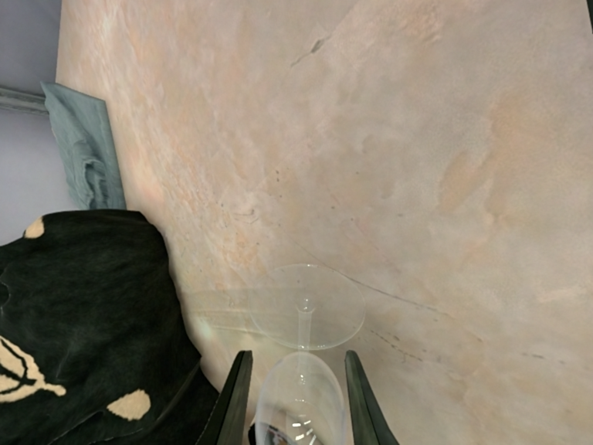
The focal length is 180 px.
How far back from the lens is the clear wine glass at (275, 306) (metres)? 0.096m
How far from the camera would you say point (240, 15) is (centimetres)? 11.7cm
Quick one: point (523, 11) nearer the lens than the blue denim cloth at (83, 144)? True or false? true
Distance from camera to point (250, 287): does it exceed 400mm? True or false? false
